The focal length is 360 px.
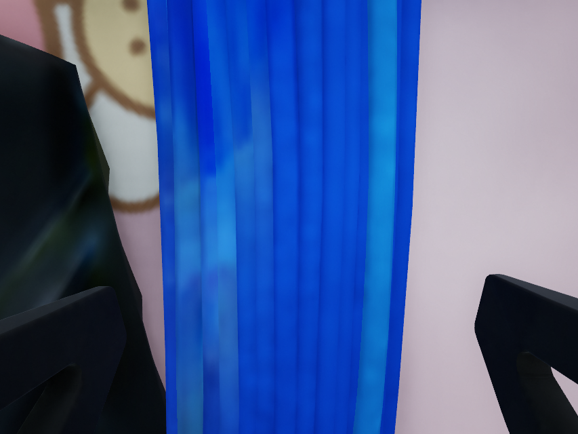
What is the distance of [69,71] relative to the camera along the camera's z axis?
0.087m

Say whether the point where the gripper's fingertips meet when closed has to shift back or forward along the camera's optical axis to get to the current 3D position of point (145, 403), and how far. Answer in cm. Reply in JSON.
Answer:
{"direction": "forward", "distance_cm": 2.0}

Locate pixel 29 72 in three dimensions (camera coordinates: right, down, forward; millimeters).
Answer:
(-54, -30, 79)

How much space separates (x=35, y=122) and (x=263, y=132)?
0.051 metres

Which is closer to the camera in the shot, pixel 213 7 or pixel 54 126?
pixel 213 7

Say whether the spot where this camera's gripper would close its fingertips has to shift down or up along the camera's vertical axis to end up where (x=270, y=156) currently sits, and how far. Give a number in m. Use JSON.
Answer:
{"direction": "up", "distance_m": 0.028}

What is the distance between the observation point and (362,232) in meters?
0.065

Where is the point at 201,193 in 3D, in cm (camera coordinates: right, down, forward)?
(-1.5, -0.4, 6.3)

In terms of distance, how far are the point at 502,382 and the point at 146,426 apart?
8.3 cm

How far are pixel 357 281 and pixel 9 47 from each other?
8.8 centimetres

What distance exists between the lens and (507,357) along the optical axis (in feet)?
0.202

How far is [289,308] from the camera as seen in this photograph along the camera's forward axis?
2.47 inches

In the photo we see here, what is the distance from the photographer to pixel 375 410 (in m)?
0.067

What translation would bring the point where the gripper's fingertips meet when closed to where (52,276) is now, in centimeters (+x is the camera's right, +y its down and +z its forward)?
(-5.2, -0.6, 0.4)

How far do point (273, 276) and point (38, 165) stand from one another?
0.182ft

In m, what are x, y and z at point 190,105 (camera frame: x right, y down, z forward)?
(-0.017, -0.019, 0.063)

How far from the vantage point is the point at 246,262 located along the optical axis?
2.46 inches

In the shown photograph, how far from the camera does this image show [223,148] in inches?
2.39

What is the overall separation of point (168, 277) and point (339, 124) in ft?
0.135

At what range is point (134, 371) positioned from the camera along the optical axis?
0.308 feet

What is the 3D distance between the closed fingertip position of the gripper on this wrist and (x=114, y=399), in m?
0.050

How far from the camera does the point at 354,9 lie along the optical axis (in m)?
0.062
